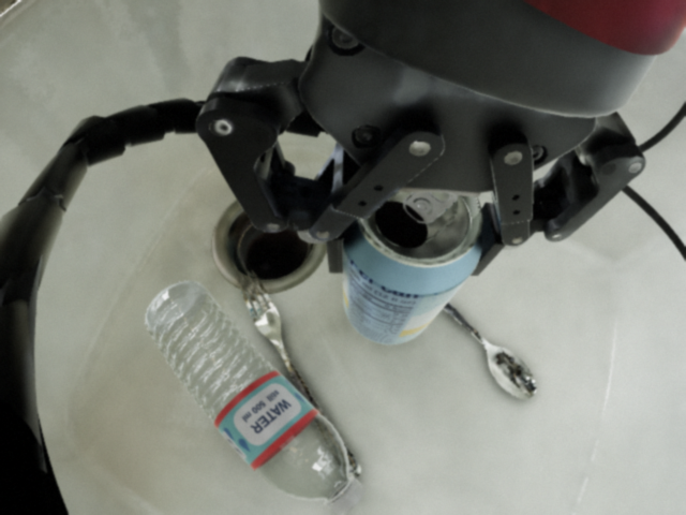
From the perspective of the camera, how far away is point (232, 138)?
74mm

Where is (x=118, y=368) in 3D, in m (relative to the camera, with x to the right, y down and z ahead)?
(-0.203, 0.100, 0.228)

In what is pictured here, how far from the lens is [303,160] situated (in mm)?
319

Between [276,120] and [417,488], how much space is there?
0.831ft

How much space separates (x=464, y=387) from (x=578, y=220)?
0.571ft

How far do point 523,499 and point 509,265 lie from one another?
0.695 ft

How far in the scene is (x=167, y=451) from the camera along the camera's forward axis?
0.201m

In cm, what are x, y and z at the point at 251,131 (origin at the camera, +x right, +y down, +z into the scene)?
(-2.2, -3.1, 7.2)

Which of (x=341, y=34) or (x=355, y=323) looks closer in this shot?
(x=341, y=34)

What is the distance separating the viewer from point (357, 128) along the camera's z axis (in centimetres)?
7.8

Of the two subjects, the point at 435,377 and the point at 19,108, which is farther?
the point at 435,377

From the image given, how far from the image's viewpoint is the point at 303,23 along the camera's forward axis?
7.80 inches

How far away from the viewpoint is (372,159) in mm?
81

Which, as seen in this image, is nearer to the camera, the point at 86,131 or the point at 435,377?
the point at 86,131

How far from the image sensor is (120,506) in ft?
0.517

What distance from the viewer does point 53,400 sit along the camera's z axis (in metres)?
0.183

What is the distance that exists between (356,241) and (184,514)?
25.4 cm
